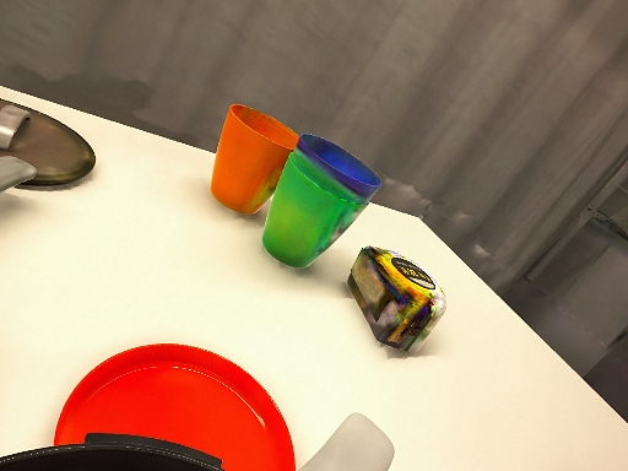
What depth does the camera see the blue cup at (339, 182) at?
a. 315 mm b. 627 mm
a
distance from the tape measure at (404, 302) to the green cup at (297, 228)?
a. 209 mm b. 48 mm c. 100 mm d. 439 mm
c
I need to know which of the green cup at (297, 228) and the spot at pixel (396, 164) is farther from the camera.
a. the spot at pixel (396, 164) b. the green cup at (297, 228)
a
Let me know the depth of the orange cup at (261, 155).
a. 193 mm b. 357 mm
b
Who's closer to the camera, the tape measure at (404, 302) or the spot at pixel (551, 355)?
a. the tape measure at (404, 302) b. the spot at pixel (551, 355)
a
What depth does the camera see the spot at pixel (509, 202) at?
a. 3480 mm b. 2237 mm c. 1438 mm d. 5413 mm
c
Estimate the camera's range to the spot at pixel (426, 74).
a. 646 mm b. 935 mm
b
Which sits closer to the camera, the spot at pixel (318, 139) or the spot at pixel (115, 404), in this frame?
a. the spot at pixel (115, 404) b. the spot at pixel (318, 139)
a
